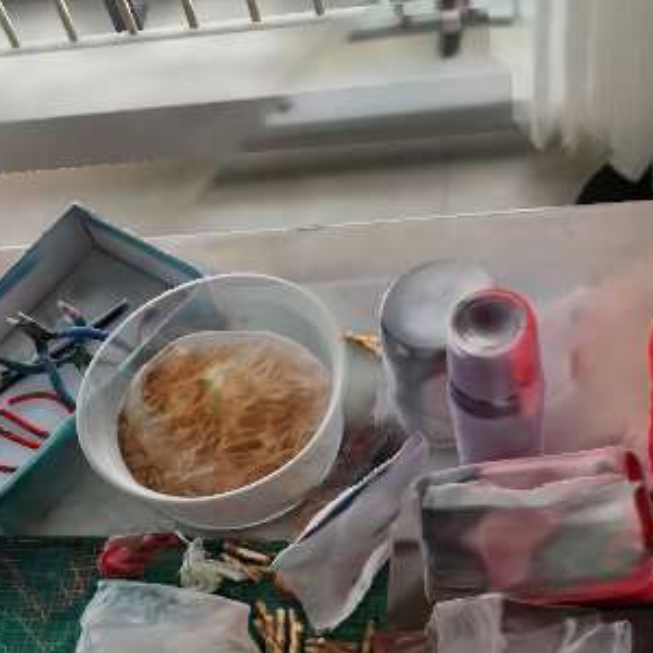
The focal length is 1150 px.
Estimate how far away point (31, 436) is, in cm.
109.9
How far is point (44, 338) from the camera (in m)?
1.12
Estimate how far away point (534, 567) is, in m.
0.79
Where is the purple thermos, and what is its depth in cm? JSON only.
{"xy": [508, 421], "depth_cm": 80.8}
